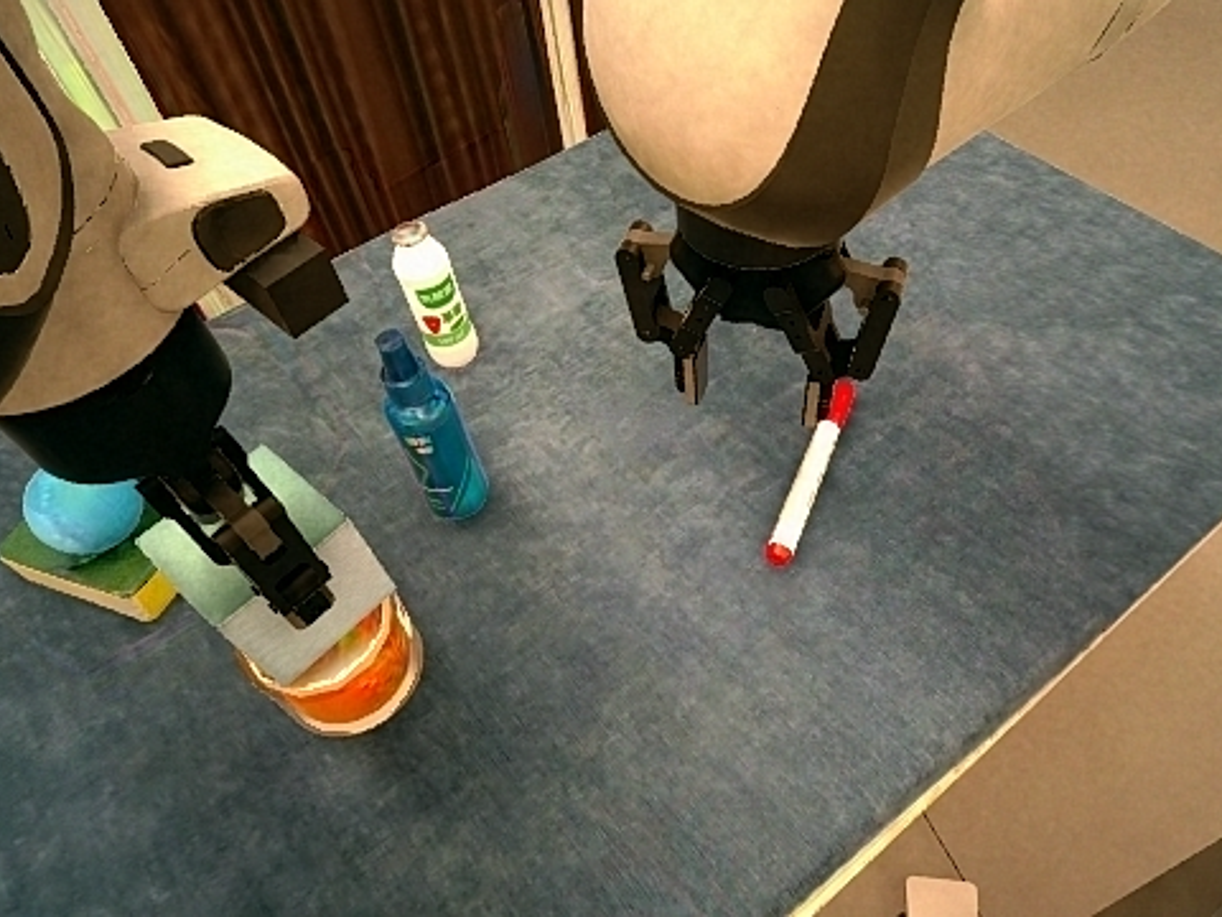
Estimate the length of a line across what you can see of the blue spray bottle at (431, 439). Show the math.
Physical size ≈ 4.0 cm
Edge pixels: (402, 452), (465, 425)
Size in pixels = sqrt((465 - 402)^2 + (452 - 425)^2) = 69 px
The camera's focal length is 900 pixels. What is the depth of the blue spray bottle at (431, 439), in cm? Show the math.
Depth = focal length * physical size / size in pixels = 900 * 4.0 / 69 = 52.2 cm
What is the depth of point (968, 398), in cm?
61.8
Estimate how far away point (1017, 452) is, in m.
0.59
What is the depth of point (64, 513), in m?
0.52
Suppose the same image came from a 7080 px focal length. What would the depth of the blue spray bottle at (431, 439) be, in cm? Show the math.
Depth = focal length * physical size / size in pixels = 7080 * 4.0 / 69 = 410.4 cm
